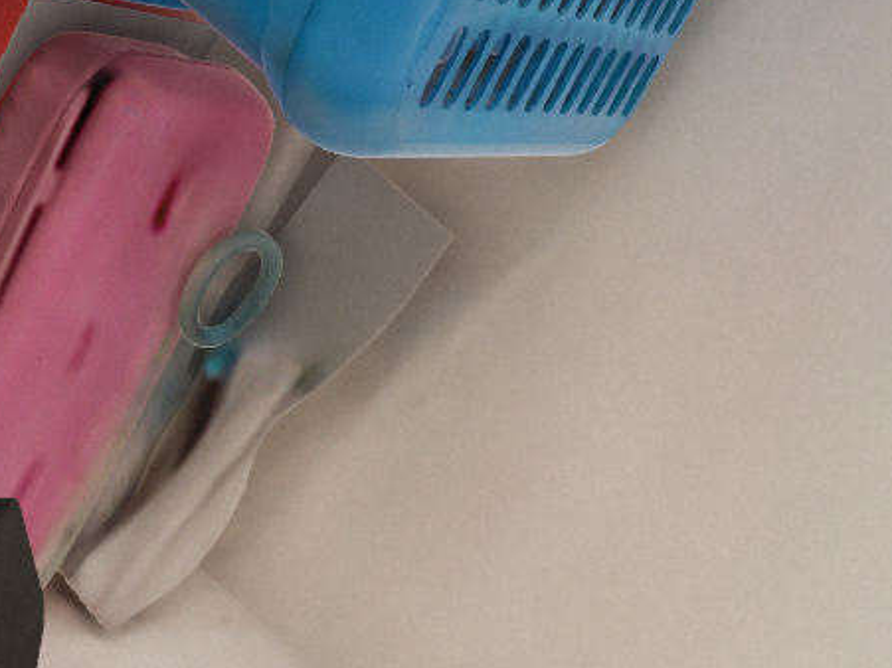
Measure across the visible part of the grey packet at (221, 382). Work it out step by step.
True span ~ 15.8 cm
Edge pixels: (65, 580), (385, 177)
Apparent span = sqrt((385 - 65)**2 + (580 - 177)**2) = 515 px
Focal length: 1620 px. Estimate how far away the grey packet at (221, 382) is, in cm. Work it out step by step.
Distance from the camera = focal length * true span / apparent span = 1620 * 15.8 / 515 = 49.7 cm
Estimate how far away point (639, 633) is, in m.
0.486
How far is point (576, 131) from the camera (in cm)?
41.1
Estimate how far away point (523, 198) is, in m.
0.485
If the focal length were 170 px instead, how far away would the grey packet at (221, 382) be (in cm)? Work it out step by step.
Distance from the camera = focal length * true span / apparent span = 170 * 15.8 / 515 = 5.2 cm
